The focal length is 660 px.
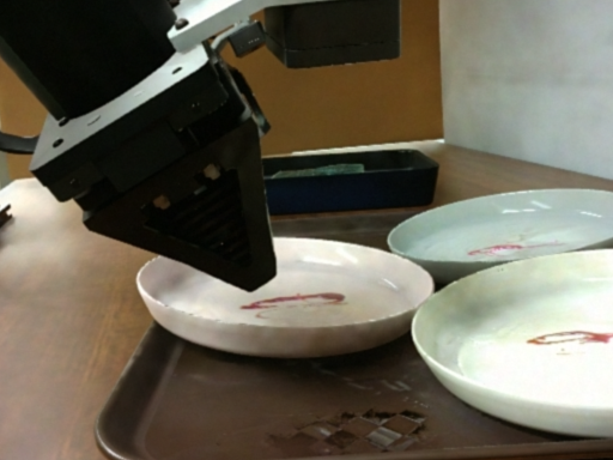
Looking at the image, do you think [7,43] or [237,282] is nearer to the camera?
[7,43]

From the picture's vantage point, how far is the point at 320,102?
124.5 cm

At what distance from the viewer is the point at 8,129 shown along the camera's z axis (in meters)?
1.148

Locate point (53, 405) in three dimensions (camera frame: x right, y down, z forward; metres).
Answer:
(-0.128, 0.089, 0.332)

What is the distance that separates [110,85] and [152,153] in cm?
2.9

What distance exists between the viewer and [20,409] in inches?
13.00

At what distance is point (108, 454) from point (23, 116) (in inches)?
40.46

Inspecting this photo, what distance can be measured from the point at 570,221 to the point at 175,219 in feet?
1.289

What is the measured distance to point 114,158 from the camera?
0.652 ft

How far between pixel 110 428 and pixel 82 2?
0.175 metres

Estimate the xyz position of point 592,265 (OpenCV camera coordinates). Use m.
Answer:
(0.174, 0.021, 0.403)

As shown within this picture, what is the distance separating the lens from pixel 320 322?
38.9cm

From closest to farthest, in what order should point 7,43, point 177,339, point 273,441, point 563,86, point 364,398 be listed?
1. point 7,43
2. point 273,441
3. point 364,398
4. point 177,339
5. point 563,86

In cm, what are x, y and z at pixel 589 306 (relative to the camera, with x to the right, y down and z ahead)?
(16.0, 4.3, 37.5)

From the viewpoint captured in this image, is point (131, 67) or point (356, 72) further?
point (356, 72)

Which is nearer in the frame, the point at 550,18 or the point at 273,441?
the point at 273,441

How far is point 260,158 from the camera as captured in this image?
0.230 metres

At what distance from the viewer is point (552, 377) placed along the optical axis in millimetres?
306

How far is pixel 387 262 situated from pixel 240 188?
251 millimetres

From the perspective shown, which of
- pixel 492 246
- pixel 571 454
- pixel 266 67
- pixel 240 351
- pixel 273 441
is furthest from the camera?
pixel 266 67

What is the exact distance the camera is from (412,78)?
127.2 cm

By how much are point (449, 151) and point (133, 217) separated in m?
1.009

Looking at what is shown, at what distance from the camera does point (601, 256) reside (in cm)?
40.2
